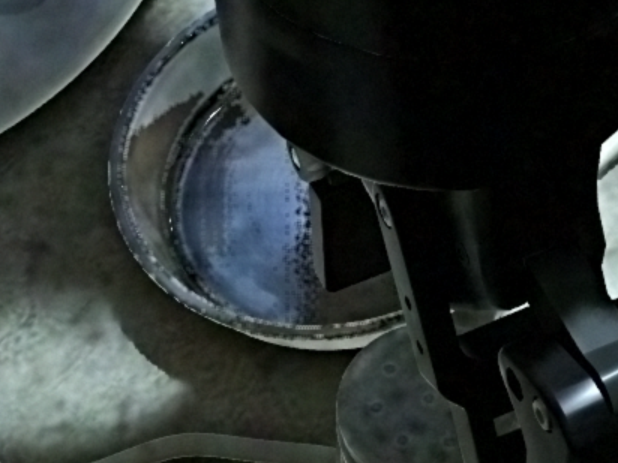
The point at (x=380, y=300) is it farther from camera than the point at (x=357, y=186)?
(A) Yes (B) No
A
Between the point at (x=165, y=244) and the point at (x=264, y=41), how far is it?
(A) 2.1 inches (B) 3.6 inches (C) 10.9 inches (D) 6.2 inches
C
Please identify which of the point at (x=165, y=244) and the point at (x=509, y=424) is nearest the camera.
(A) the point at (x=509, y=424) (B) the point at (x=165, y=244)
A
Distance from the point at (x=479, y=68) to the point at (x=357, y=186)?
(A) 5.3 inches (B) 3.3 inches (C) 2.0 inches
A
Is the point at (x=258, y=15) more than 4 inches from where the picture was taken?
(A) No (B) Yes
B
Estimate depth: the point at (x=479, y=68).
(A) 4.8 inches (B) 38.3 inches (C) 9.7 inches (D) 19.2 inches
C
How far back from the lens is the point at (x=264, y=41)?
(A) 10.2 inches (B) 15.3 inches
A
